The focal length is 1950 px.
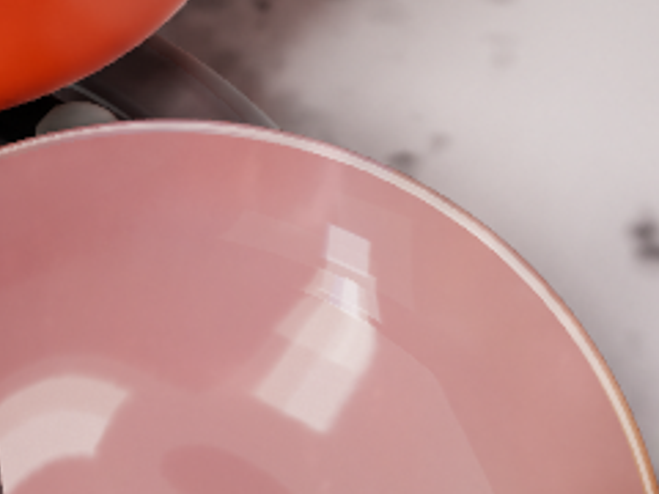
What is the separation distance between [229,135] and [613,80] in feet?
0.177

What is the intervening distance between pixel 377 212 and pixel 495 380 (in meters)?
0.021

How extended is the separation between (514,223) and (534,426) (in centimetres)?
4.1

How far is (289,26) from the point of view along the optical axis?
0.235 m

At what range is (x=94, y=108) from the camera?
0.694 ft

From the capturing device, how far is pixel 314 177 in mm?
195

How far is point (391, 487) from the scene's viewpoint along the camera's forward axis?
18.9cm

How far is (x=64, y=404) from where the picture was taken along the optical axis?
0.195m

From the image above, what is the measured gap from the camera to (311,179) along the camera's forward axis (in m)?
0.196

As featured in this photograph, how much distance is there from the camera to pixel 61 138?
0.197 meters

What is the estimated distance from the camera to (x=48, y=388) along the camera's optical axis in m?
0.195

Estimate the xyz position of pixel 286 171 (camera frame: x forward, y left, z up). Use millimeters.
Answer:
(196, 4, 8)

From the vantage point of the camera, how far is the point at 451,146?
22.6 cm

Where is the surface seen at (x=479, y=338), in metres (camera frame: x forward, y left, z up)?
(0.190, -0.015, -0.009)

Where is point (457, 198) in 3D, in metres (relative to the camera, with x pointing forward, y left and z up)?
(0.224, -0.015, 0.006)
